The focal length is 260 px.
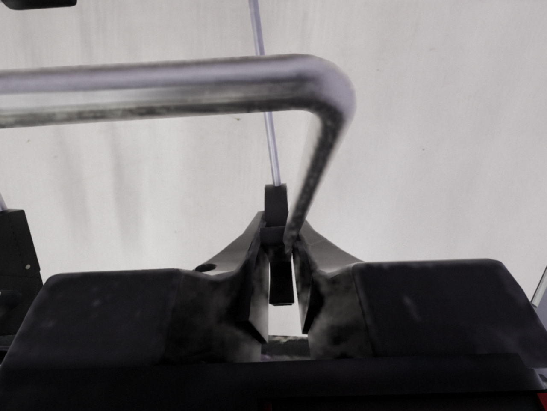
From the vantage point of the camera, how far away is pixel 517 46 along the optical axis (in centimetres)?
19.8

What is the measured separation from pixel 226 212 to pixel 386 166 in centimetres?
14.3

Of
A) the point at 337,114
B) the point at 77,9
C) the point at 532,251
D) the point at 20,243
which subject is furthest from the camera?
the point at 532,251

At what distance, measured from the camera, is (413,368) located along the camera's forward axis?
0.084 feet

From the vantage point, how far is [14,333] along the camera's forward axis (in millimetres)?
143

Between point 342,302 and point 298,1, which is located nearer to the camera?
point 342,302

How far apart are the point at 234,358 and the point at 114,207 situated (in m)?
0.20

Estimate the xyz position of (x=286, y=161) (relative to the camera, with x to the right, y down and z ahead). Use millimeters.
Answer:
(11, -37, 213)

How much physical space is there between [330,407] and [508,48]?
28.3cm

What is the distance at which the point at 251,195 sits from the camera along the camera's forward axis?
0.22 m

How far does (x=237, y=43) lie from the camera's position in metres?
0.19

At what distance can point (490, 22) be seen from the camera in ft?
0.63

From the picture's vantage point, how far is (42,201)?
21.0cm

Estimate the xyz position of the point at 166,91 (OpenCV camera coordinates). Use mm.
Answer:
(-9, -9, 21)

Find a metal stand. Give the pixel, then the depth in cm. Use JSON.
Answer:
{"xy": [325, 132], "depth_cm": 2.8}

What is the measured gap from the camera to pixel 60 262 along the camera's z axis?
0.742 ft

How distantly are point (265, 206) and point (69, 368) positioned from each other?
0.340 feet

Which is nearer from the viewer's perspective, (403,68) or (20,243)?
(20,243)
